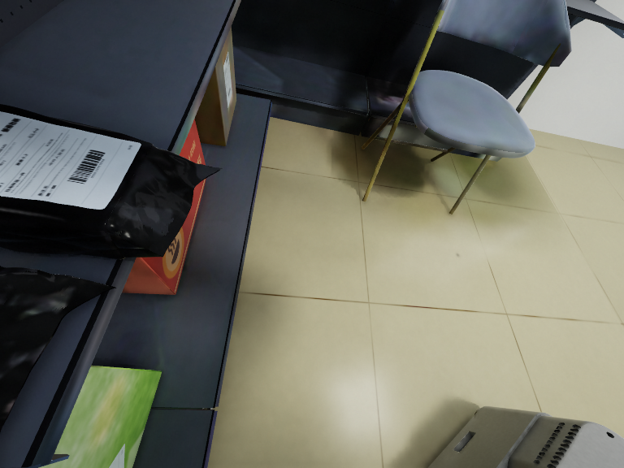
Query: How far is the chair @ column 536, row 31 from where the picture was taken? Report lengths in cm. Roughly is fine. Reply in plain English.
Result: Approximately 86cm.
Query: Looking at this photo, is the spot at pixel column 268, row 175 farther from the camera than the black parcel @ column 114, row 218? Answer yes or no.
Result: yes
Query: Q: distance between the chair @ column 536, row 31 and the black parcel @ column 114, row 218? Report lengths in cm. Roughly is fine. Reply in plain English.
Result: That's roughly 133cm.
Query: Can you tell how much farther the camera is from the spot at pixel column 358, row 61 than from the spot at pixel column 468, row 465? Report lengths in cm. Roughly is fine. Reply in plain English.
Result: The spot at pixel column 358, row 61 is 79cm farther back.
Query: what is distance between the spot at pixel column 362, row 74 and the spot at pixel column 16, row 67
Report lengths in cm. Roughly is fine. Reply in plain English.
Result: Roughly 149cm in a straight line.
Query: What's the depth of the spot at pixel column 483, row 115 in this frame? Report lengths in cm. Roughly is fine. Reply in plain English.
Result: Around 87cm.
